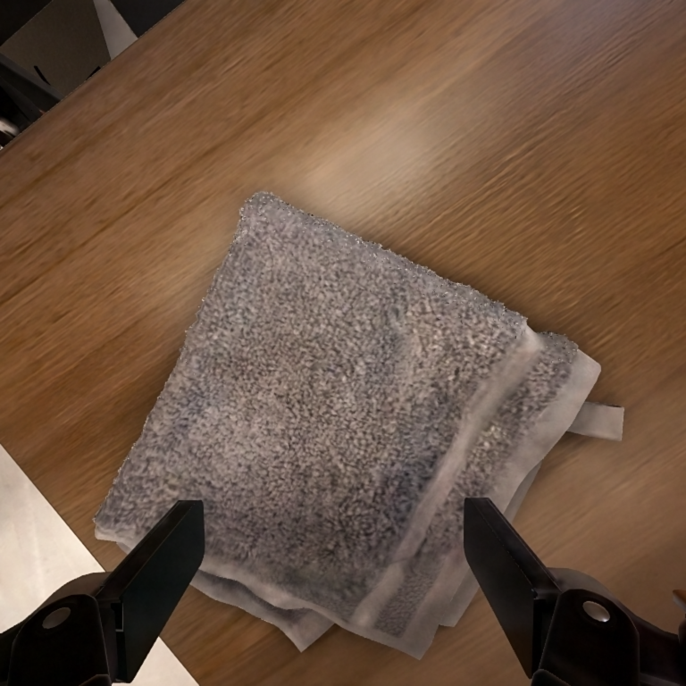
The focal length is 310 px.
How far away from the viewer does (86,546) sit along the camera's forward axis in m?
0.17

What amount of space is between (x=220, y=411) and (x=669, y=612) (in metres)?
0.27

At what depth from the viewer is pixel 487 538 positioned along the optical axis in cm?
8.7

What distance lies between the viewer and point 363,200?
0.16 metres

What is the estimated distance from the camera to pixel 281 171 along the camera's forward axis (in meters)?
0.15

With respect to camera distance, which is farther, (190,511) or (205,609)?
(205,609)

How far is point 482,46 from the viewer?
0.15 metres

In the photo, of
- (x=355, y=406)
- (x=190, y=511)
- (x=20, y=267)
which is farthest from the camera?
(x=20, y=267)

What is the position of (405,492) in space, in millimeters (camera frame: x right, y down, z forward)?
(29, 68, 142)

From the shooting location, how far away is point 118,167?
0.15m

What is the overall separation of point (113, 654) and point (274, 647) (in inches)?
5.86

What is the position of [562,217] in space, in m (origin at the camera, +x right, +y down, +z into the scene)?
(0.110, -0.063, 0.156)

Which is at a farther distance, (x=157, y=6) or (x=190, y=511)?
(x=157, y=6)

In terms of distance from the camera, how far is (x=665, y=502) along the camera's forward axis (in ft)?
0.55

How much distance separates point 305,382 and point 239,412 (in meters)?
0.04

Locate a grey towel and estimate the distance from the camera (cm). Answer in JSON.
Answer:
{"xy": [407, 375], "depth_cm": 14.0}

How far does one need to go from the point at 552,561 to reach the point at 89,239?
0.30 metres

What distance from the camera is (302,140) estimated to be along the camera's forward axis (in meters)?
0.15
